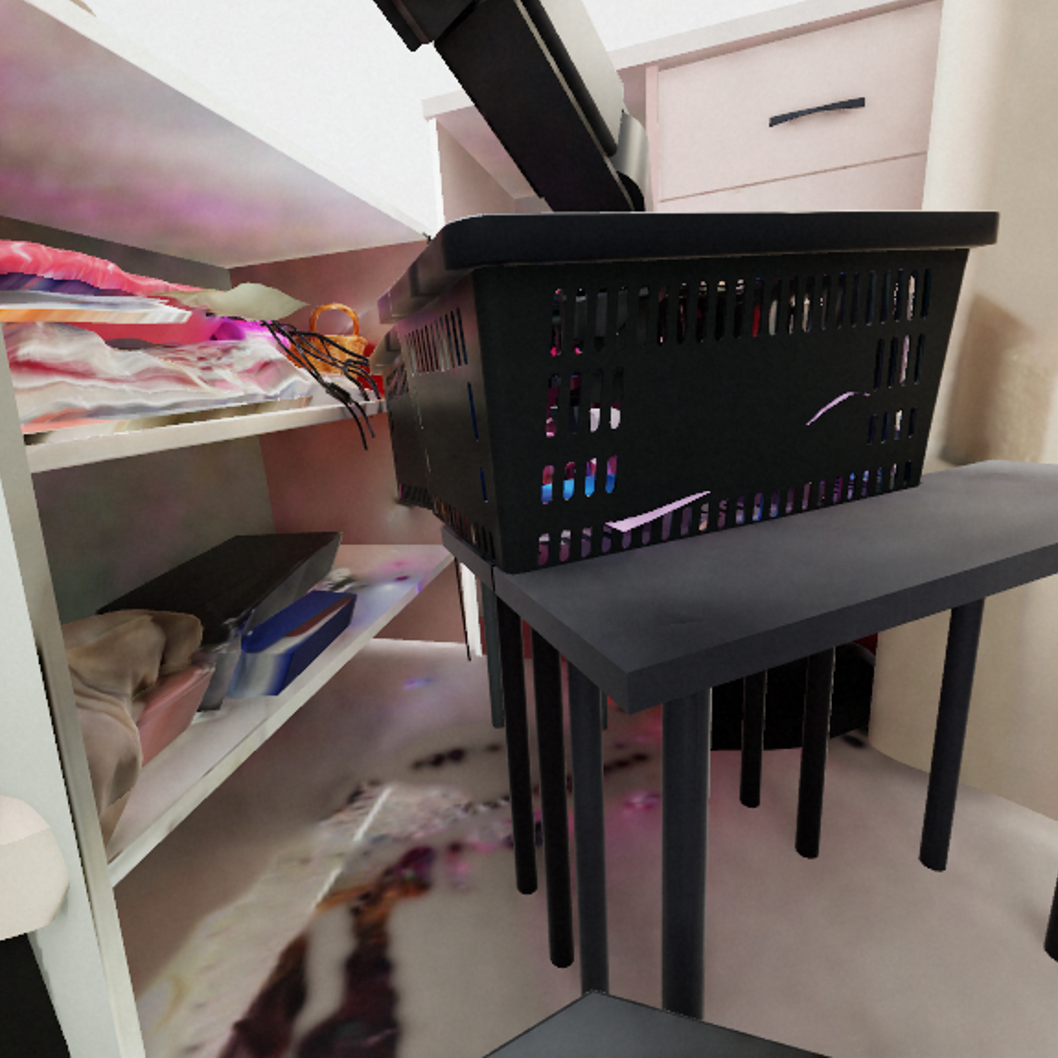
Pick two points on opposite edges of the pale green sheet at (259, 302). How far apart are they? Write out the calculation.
Actual span ~ 13.4 cm
Edges: (180, 302), (304, 302)
Span in pixels = 304 - 180 = 124 px
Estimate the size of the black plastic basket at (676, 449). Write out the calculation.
Actual span ~ 43.6 cm
Edges: (410, 395), (939, 389)
Span in pixels = sqrt((939 - 410)**2 + (395 - 389)**2) = 529 px
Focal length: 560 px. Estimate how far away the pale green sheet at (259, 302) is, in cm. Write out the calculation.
Depth = focal length * actual span / span in pixels = 560 * 13.4 / 124 = 60.5 cm
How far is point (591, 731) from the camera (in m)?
0.391
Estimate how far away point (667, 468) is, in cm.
38.6
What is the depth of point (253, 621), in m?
0.650
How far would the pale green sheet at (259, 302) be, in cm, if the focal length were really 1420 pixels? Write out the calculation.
Depth = focal length * actual span / span in pixels = 1420 * 13.4 / 124 = 153.5 cm
